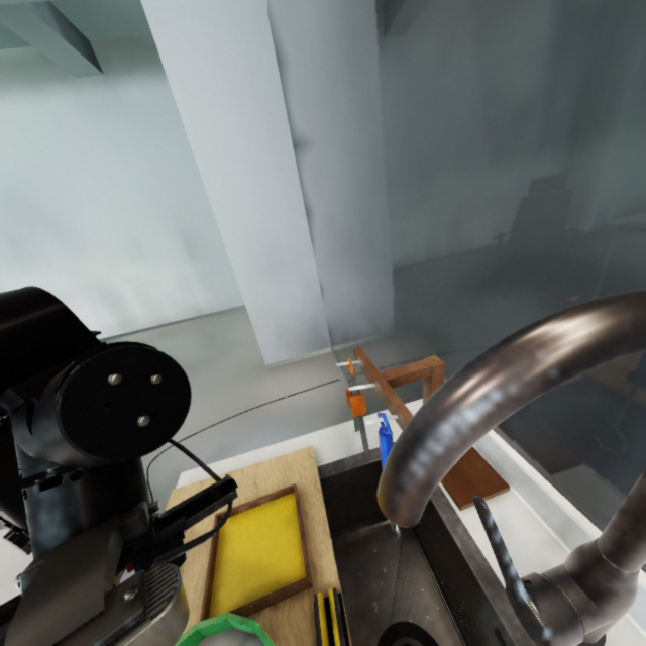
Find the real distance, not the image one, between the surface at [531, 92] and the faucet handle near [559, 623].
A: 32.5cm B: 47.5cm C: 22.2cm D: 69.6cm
B
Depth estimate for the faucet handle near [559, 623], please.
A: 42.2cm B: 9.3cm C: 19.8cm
C
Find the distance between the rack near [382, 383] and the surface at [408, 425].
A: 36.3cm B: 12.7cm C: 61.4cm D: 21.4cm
D
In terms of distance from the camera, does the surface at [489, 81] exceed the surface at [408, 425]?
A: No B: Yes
B
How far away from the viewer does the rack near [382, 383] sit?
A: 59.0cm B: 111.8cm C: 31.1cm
C
